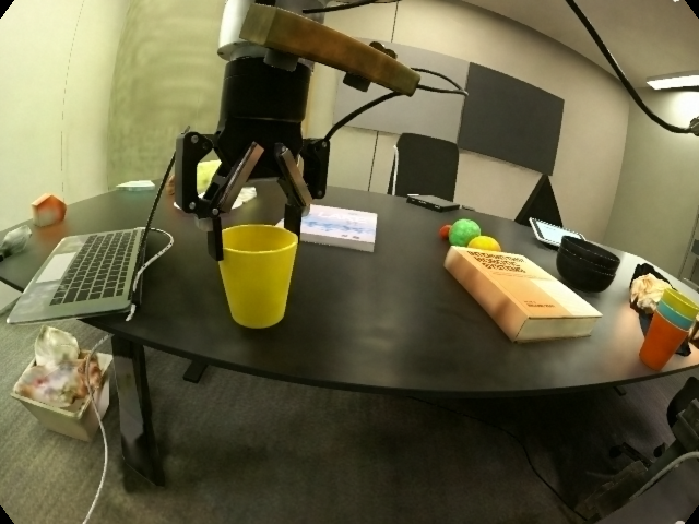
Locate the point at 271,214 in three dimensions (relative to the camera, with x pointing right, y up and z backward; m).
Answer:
(-0.200, 0.122, -0.728)

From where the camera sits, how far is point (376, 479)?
764 millimetres

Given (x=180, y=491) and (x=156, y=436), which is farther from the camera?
(x=156, y=436)

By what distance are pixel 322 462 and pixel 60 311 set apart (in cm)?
88.2

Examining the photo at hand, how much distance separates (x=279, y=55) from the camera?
0.13 metres

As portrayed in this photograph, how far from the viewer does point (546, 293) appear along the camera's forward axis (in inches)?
15.37

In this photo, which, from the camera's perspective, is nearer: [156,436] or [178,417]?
[156,436]

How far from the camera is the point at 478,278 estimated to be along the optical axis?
431 millimetres

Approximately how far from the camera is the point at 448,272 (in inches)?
20.80

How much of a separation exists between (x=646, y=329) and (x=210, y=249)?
791 mm

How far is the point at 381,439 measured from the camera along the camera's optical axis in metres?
0.93

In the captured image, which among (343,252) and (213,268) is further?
(343,252)

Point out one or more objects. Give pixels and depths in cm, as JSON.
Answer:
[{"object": "orange cup", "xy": [659, 349], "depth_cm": 25.6}, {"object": "yellow cup", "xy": [272, 252], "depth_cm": 23.2}, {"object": "white blue book", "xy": [352, 233], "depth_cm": 60.2}, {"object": "thick book", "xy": [554, 314], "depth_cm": 32.3}, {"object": "waste bin", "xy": [61, 373], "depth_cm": 59.8}]

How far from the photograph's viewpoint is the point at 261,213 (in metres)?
0.73

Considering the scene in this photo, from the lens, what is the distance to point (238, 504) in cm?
60.3

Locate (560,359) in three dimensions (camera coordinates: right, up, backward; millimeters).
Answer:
(275, -127, -298)

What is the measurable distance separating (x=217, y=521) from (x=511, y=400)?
129.4 centimetres

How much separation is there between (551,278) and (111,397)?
4.728 feet
